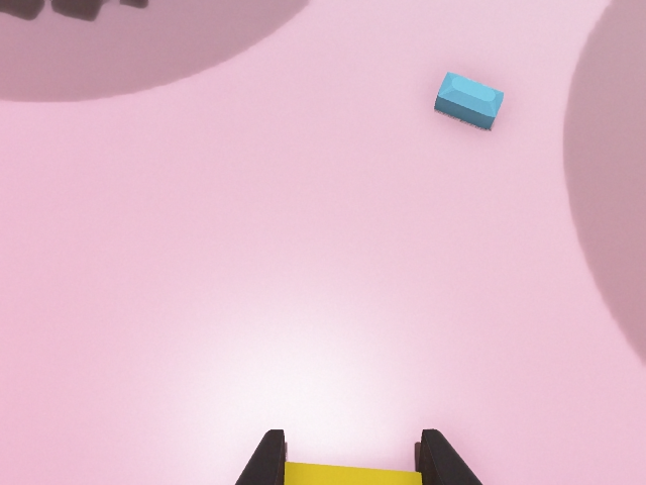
### Give the depth of the small blue block at (477,108) relative to the camera.
Approximately 6.4 inches

### Report the point-to-point distance between the small blue block at (477,108) and the point at (491,93).
Approximately 0.2 inches

### Please compute the straight-line distance between the point at (321,482) and the point at (285,482).
Approximately 0.3 inches

### Let me know the depth of the point at (422,475).
Approximately 5.1 inches

### what is distance between the point at (422,475) and the point at (342,477)
Approximately 0.6 inches

### From this vantage point, how far off is the point at (321,482)?
Approximately 5.1 inches

